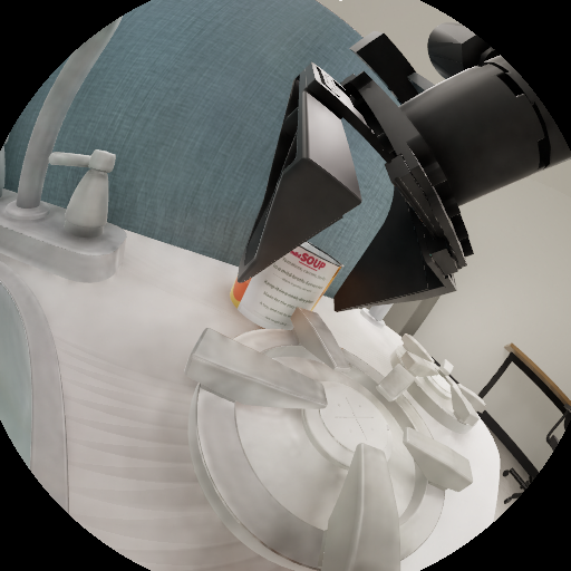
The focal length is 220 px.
Where along the depth axis is the tap handle at pixel (93, 199), counting from the camera? In m, please. Number only. 0.074
So how far away from us is the spot at pixel (315, 261) in this picture? In m, please. Number only. 0.119
What distance is there between the tap handle at pixel (93, 199) and the spot at pixel (315, 261)? In m, please. Number only. 0.127
What distance separates the spot at pixel (224, 114) from the spot at pixel (368, 294)? In m, please. Number only. 0.179
Is it the case that the spot at pixel (368, 294) lies farther from the camera than the spot at pixel (345, 496)? True or false? True.
depth from camera for the spot at pixel (245, 310)
In m, please. Number only. 0.133
What's the range from the camera to the spot at pixel (245, 46)? In m, please. Number only. 0.101
